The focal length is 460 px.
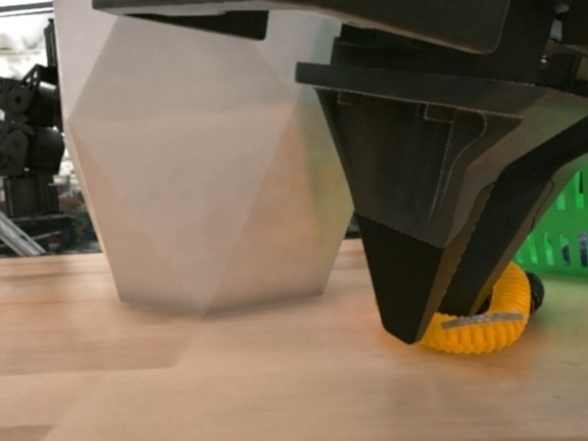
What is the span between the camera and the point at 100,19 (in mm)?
166

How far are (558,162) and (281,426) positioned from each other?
97 millimetres

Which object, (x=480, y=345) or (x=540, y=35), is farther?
(x=480, y=345)

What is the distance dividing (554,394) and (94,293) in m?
0.21

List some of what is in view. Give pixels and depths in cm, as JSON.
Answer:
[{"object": "yellow spring keychain", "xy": [457, 331], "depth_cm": 14.1}]

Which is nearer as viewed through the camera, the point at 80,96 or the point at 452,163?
the point at 452,163

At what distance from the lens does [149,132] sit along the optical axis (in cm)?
16.5

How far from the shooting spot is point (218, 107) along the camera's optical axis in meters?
0.16

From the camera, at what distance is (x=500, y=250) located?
13.6 centimetres

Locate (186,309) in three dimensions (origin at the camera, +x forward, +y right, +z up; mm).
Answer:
(191, -45, -38)

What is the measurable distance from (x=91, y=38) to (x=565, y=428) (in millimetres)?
184

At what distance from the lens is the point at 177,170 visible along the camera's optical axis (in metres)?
0.17

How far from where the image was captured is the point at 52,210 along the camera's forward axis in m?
0.66

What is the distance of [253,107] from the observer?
0.530ft

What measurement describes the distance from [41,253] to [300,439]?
1.323 ft

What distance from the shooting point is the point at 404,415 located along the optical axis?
4.06 inches

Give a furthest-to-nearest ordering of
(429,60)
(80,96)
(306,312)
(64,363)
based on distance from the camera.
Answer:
(306,312), (80,96), (64,363), (429,60)

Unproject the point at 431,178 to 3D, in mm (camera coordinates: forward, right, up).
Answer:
(111, 32, 10)
